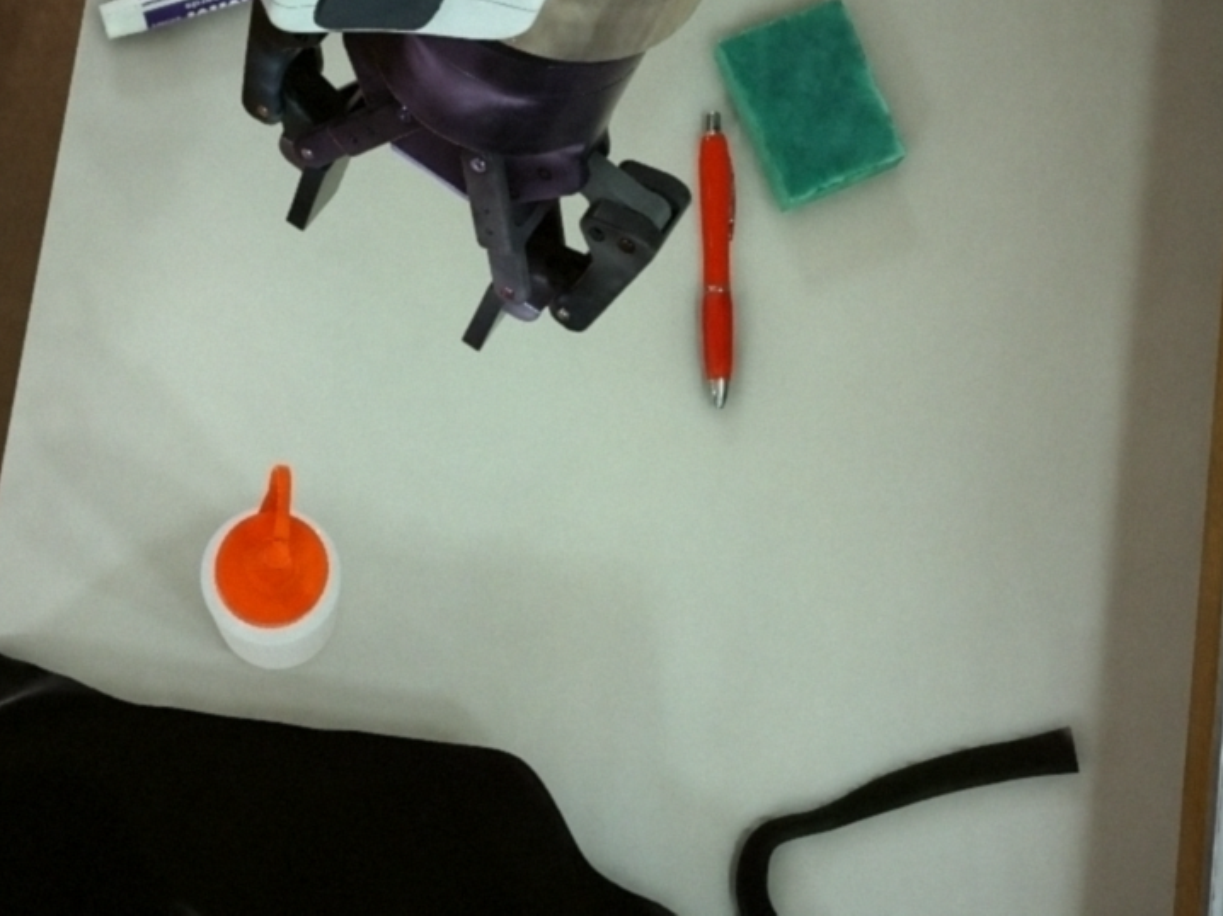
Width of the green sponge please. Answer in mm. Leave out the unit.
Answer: 63
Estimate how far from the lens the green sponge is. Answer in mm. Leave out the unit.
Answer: 993
